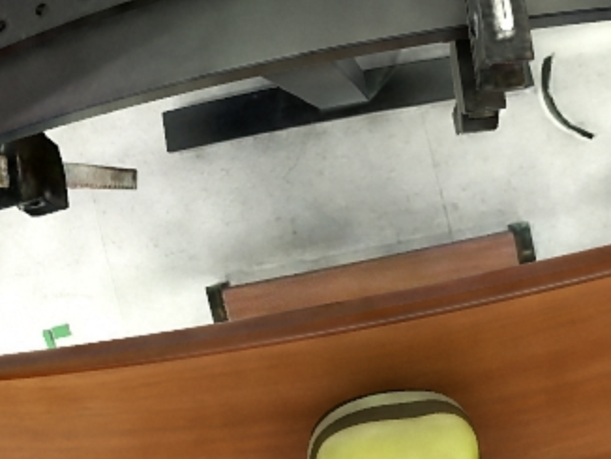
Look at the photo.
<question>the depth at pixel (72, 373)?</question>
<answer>207 mm</answer>
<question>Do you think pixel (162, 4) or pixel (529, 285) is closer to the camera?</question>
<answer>Pixel (529, 285)</answer>
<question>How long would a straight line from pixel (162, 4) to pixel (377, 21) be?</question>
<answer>96 mm</answer>
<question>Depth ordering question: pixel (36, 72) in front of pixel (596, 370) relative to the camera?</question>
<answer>No</answer>
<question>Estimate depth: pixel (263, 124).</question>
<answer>902 mm</answer>
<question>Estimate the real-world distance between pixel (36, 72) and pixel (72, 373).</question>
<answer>142 mm</answer>
